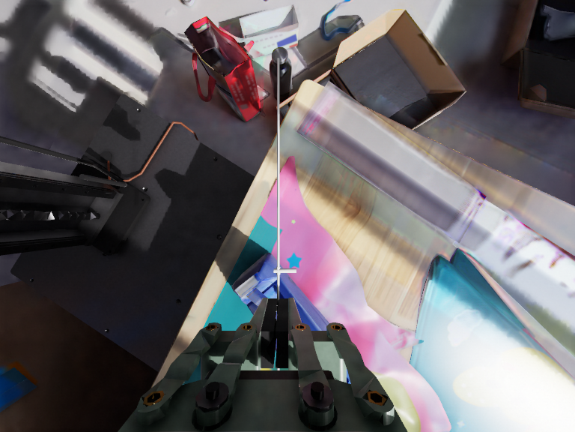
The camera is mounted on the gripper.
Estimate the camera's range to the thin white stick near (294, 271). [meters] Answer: About 0.169 m.
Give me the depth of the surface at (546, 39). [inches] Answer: I'd say 31.6 in.
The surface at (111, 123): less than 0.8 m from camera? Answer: Yes
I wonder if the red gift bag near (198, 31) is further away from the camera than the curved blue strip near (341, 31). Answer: No
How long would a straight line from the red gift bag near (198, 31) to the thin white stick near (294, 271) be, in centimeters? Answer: About 80.7 cm, straight-line.
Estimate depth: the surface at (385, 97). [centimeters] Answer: 79.9 cm or so.
